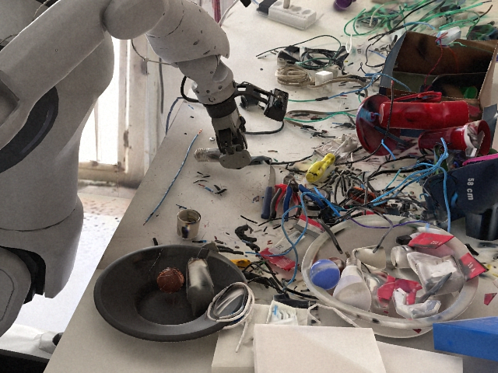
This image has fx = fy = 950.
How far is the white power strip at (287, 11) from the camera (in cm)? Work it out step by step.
True span ≈ 16.4 cm
Endpoints: (260, 2), (315, 20)
Apparent span = √((315 − 260)² + (20 − 2)²) = 58 px
Depth = focal length × true span / apparent span = 950 × 16.4 / 58 = 268.6 cm
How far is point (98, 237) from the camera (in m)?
3.356
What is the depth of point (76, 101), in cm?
158.6
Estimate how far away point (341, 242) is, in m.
1.639
